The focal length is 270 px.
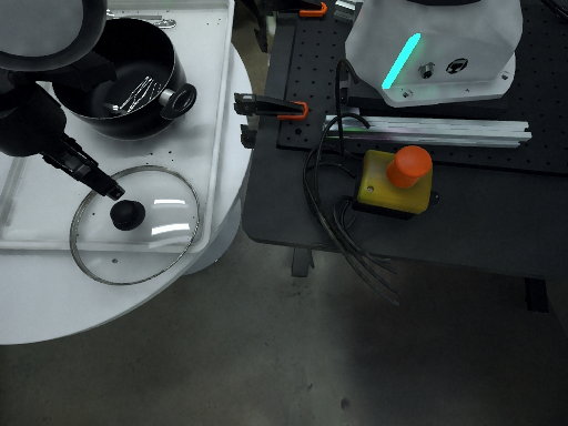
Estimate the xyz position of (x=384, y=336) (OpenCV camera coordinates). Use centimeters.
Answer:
(41.3, 50.9, 112.7)

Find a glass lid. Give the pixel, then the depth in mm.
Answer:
(110, 249), 483 mm

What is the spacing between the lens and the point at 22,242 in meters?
0.521

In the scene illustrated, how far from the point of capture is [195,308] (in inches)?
46.71

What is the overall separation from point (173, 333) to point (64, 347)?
468 mm

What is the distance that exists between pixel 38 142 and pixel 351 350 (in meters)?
1.174

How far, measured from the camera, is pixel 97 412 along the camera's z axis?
109.5 centimetres

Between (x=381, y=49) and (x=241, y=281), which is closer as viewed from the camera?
(x=381, y=49)

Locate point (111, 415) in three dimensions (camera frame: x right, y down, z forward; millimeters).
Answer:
(-687, 806, 1089)

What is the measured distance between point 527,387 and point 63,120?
1.605 m

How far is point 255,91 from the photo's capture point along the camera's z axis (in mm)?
1479

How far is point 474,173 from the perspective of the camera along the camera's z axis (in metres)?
0.388

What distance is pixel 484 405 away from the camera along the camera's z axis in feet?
3.438

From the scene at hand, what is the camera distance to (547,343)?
1.096 metres

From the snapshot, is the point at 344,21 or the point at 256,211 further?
the point at 344,21

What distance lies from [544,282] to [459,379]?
51.5cm

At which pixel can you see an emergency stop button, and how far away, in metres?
[405,166], 0.289 metres

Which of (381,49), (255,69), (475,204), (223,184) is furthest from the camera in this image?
(255,69)

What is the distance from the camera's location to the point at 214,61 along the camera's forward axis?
0.656m
